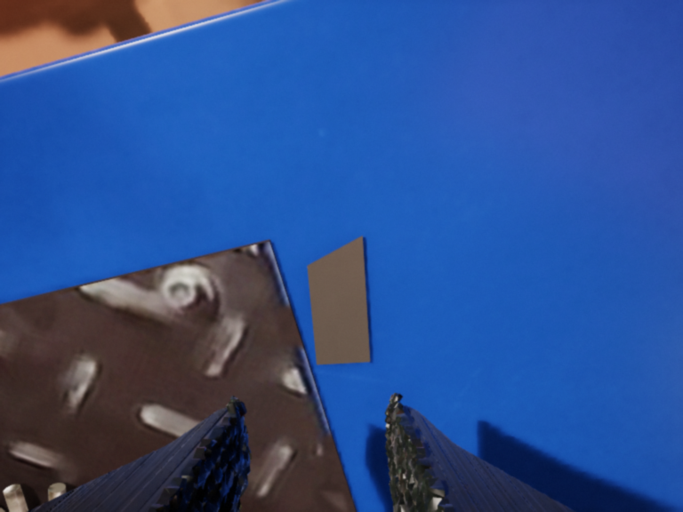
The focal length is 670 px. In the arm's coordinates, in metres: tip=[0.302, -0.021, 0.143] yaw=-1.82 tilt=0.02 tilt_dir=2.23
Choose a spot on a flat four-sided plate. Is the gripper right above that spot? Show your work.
Flat four-sided plate: at (340, 338)
Where the gripper would land: (325, 328)
Offset right in the image ≈ 0.004 m
Offset up in the image ≈ -0.003 m
Image right, in the arm's axes = (cos(yaw), sin(yaw)) = (cos(-1.82), sin(-1.82)) = (-0.247, -0.969)
Image up, in the arm's axes = (-sin(yaw), cos(yaw)) = (0.969, -0.247)
Move = offset right · image right + offset up · image up = 0.004 · (-0.247, -0.969) + (-0.003) · (0.969, -0.247) = (-0.004, -0.003) m
New position = tip + move = (0.302, -0.021) + (-0.004, -0.003) = (0.298, -0.024) m
Length of the move = √((-0.004)² + (-0.003)²) = 0.005 m
Lined up (within 0.02 m)? 0.005 < 0.02, so yes
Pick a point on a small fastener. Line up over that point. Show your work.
Small fastener: at (15, 500)
Where the gripper would land: (325, 328)
Offset right in the image ≈ -0.099 m
Offset up in the image ≈ -0.058 m
Image right, in the arm's axes = (cos(yaw), sin(yaw)) = (cos(-1.82), sin(-1.82)) = (-0.247, -0.969)
Image up, in the arm's axes = (-sin(yaw), cos(yaw)) = (0.969, -0.247)
Move = offset right · image right + offset up · image up = -0.099 · (-0.247, -0.969) + (-0.058) · (0.969, -0.247) = (-0.032, 0.110) m
New position = tip + move = (0.302, -0.021) + (-0.032, 0.110) = (0.270, 0.089) m
Length of the move = √((-0.032)² + 0.110²) = 0.115 m
Lined up to begin with (within 0.02 m)? 0.115 ≥ 0.02, so no
